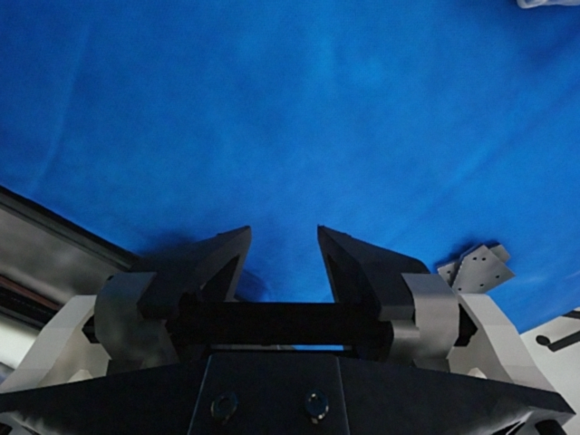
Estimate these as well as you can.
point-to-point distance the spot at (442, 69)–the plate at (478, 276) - 7.8 in.
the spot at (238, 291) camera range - 10.4 in.
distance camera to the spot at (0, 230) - 10.1 in.
